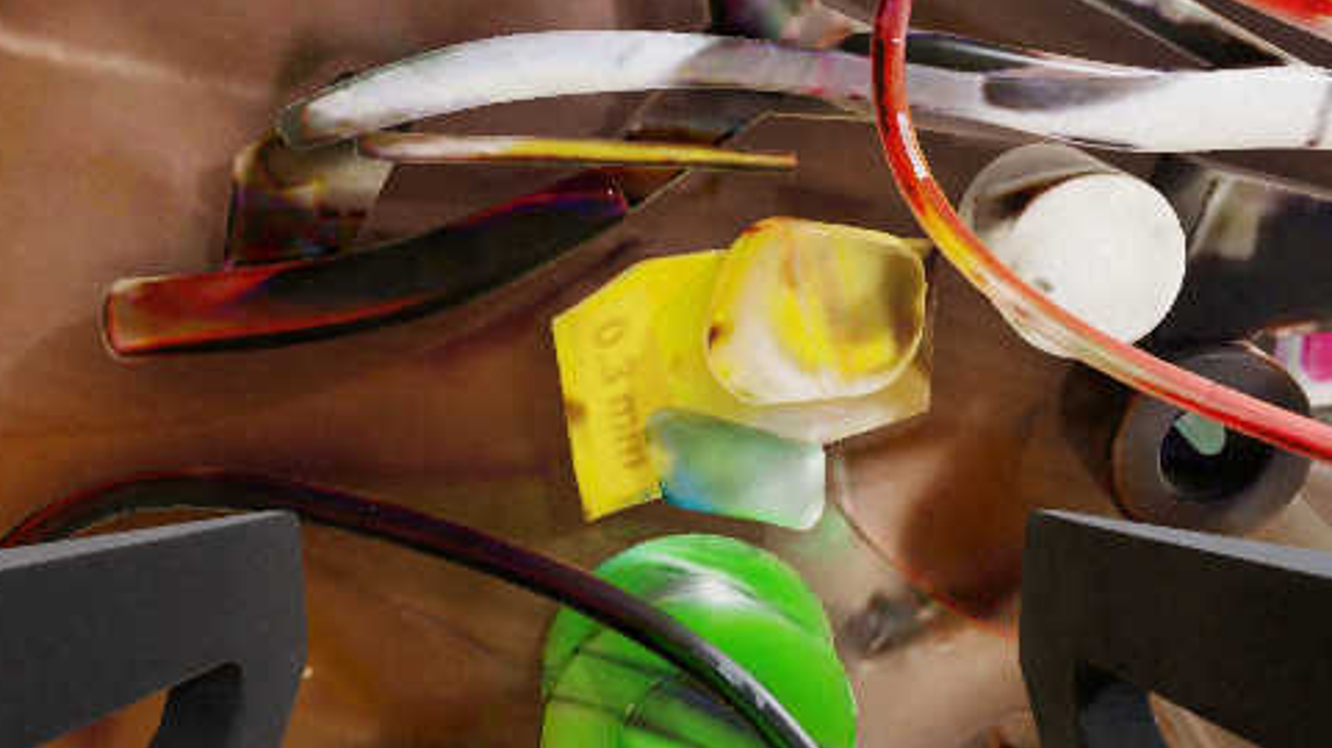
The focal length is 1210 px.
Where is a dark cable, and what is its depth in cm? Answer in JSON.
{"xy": [59, 513], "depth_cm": 18.6}
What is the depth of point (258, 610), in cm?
9.5
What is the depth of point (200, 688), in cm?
9.1
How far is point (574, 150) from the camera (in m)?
0.168
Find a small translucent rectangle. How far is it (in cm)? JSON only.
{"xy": [782, 486], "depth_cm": 19.5}
